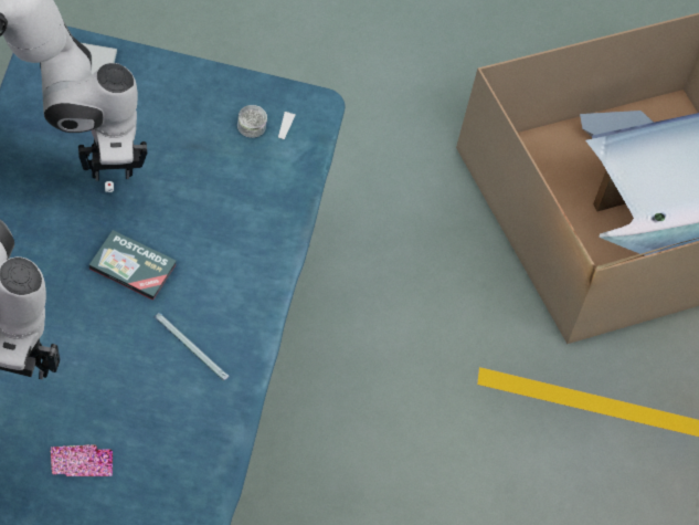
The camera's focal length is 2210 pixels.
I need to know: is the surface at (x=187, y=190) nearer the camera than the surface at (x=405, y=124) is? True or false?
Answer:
true
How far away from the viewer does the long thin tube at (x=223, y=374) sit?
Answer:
4.3 m
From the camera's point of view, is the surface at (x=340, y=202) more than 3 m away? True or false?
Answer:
true
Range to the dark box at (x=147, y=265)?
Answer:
4.4 m
